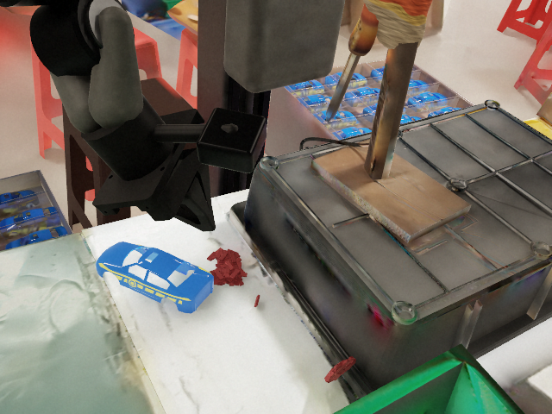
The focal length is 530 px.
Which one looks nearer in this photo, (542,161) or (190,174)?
(190,174)

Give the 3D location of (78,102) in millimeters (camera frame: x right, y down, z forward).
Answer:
(-145, -77, 386)

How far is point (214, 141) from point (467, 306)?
0.922 ft

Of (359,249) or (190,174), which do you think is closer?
(190,174)

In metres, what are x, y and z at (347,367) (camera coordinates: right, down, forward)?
(0.066, 0.149, 0.486)

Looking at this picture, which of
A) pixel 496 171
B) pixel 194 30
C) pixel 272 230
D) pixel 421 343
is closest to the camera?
pixel 421 343

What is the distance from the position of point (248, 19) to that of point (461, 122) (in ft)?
1.074

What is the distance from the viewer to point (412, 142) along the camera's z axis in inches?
26.85

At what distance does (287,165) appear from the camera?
612 mm

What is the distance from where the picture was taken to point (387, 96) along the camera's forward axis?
521 millimetres

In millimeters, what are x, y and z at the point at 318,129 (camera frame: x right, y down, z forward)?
(103, -186, 1264)

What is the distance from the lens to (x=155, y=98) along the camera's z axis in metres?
1.395

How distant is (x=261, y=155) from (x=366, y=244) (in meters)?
0.554

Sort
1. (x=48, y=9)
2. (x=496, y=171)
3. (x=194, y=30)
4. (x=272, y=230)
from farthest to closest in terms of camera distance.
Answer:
(x=194, y=30), (x=496, y=171), (x=272, y=230), (x=48, y=9)

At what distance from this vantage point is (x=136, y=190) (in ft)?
1.322

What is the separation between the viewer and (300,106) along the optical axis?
1314 mm

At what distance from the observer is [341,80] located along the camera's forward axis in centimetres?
53.3

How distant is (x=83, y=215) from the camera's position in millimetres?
1462

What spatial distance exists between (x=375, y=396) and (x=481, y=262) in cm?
19.7

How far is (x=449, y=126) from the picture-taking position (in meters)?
0.723

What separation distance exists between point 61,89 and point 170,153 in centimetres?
9.2

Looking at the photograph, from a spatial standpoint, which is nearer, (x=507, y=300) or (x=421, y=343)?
(x=421, y=343)

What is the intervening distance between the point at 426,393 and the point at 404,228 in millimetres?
164
